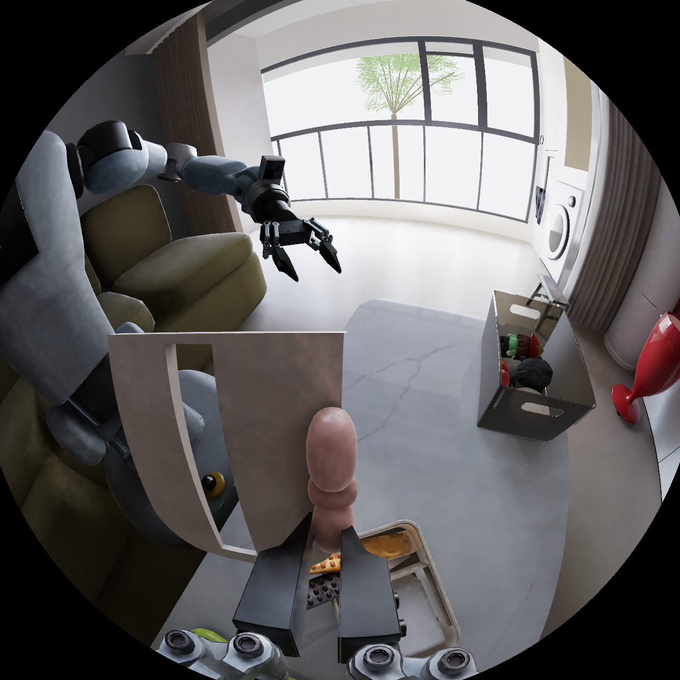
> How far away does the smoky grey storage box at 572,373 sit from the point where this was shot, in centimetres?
33.2
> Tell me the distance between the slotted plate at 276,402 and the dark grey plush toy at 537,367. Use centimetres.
53.6
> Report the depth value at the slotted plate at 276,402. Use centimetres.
8.6
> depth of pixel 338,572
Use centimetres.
18.9
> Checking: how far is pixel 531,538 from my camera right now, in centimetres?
22.6
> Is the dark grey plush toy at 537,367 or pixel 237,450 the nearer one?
pixel 237,450
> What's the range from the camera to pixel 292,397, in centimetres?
8.6
